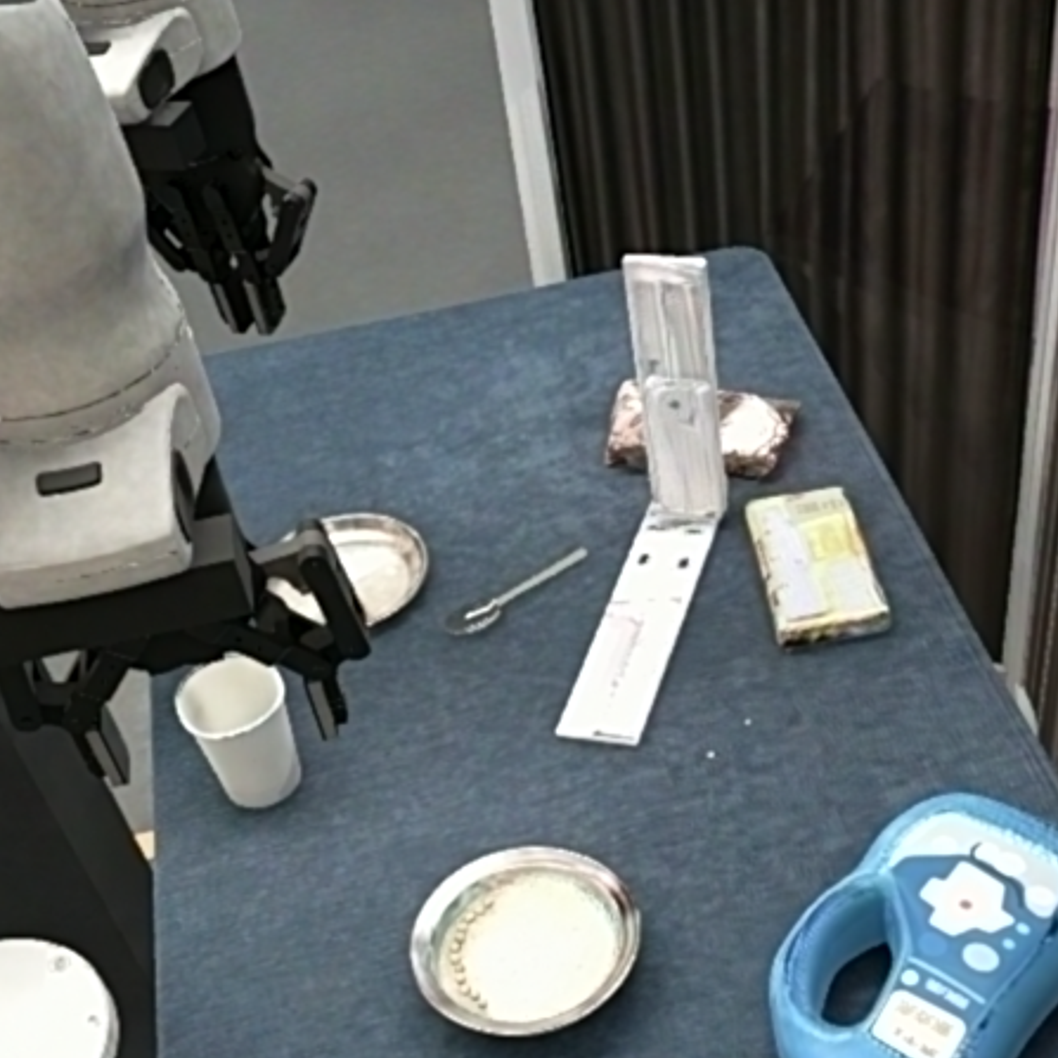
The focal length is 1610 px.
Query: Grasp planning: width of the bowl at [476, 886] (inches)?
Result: That'd be about 5.4in.
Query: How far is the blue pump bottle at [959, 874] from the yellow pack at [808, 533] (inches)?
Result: My estimate is 14.6in.
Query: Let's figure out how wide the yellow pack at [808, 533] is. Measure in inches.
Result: I'd put it at 3.1in.
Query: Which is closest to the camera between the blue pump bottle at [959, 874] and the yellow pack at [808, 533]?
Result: The blue pump bottle is closer.
